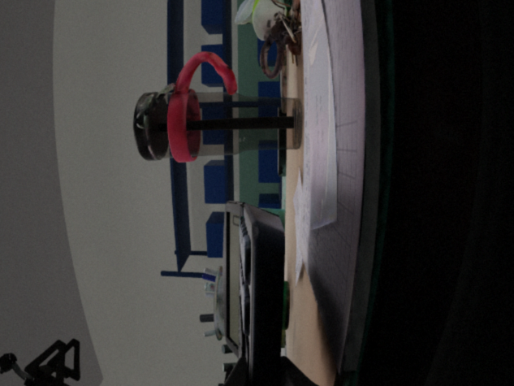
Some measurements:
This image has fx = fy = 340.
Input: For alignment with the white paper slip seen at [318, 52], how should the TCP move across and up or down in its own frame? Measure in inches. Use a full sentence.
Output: To center the white paper slip seen at [318, 52] on the tool axis, the gripper moves 1.5 in right and 6.0 in up.
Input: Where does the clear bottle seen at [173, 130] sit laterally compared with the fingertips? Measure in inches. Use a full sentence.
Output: Measured left/right from the fingertips, the clear bottle seen at [173, 130] sits 3.5 in left.
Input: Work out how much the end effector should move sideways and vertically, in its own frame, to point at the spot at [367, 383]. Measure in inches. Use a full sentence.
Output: The sideways and vertical offset from the gripper's axis to the spot at [367, 383] is 2.2 in right and 0.9 in down.
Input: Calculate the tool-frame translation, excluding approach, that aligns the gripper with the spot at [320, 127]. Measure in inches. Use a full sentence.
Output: To center the spot at [320, 127] on the tool axis, the gripper moves 1.5 in right and 4.1 in up.
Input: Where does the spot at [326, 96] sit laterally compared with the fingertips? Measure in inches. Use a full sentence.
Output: Measured left/right from the fingertips, the spot at [326, 96] sits 1.5 in right.
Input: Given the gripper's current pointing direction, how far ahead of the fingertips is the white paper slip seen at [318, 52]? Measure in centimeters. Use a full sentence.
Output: Along where the gripper points, the separation between its tips and the white paper slip seen at [318, 52] is 9.1 cm.
